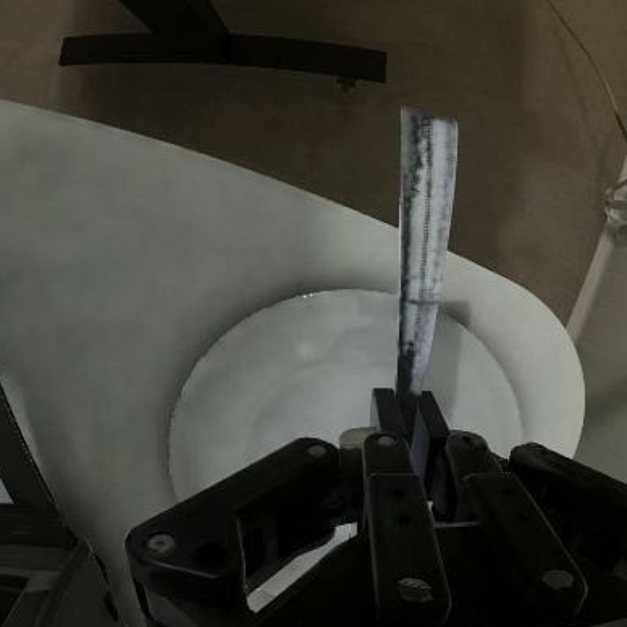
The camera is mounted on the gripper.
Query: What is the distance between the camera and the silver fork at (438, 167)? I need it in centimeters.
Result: roughly 13.8 cm
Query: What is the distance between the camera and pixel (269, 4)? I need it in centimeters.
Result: roughly 86.8 cm
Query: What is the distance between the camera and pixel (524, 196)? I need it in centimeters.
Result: roughly 91.5 cm
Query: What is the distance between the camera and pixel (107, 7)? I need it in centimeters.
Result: roughly 87.2 cm
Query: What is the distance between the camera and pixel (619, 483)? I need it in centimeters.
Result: roughly 9.5 cm
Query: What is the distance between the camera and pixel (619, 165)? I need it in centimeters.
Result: roughly 89.2 cm
